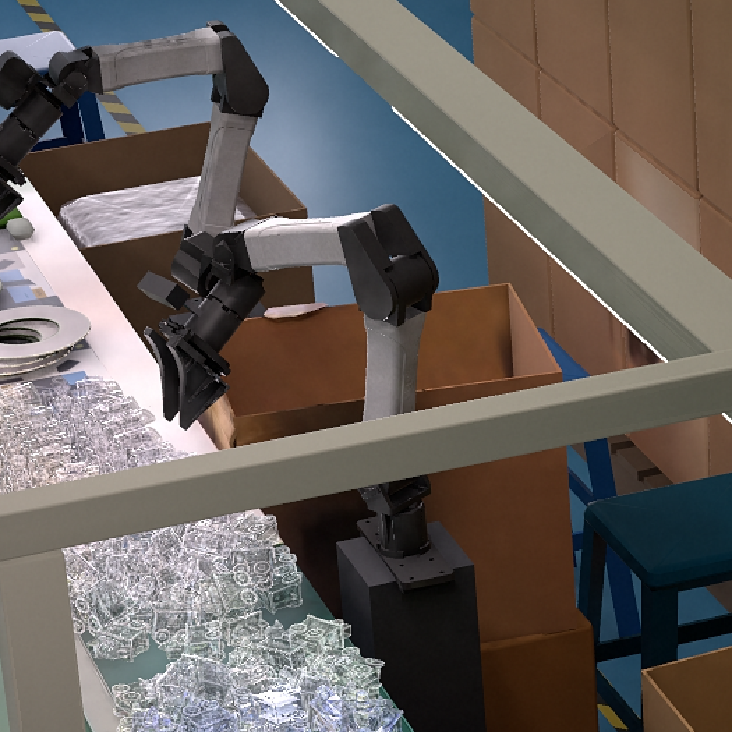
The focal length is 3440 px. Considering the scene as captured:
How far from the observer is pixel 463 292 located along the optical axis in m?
4.949

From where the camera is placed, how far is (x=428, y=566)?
4.327m

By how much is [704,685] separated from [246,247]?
94.4 centimetres

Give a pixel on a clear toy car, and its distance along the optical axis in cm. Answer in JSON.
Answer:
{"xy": [271, 710], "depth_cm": 384.3}

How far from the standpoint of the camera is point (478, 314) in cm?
496.6

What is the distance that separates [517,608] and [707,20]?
1.144 m

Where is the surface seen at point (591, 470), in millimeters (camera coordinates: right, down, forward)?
(366, 170, 5578)

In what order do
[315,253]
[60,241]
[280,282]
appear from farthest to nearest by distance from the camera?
[280,282] > [60,241] > [315,253]

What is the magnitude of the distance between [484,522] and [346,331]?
15.57 inches

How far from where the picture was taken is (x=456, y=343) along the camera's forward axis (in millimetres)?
4977

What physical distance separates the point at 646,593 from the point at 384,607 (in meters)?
0.707

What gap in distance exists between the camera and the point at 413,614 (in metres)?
4.342

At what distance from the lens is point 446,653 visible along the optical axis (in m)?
4.377

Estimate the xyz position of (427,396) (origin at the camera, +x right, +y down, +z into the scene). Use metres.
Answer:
(0.083, 0.041, 4.630)

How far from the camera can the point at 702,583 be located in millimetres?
4924

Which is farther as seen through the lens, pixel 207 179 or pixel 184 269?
pixel 207 179

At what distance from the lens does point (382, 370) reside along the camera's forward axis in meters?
4.264

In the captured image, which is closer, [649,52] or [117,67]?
[117,67]
